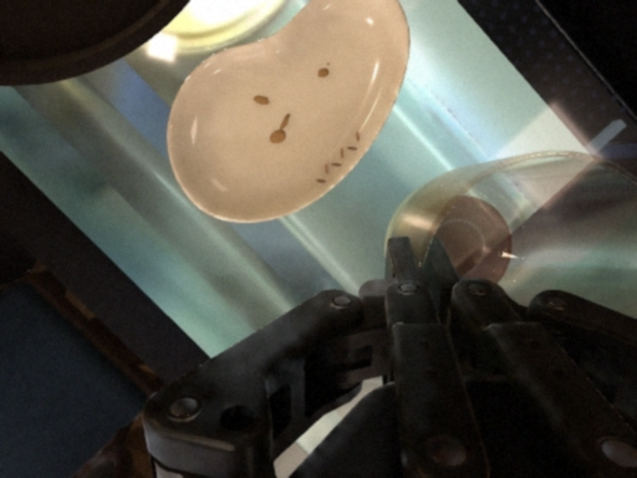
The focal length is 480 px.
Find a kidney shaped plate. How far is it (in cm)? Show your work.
Position in the image: (319, 95)
Edge pixels: (175, 177), (410, 46)
Size in the image = √((410 - 175)² + (177 - 46)²) = 269 px
True size ≈ 18.8 cm
Distance from the camera = focal length × true size / size in the image = 480 × 18.8 / 269 = 33.5 cm
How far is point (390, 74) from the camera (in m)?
0.336
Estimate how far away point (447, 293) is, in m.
0.133
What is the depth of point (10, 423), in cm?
118.9
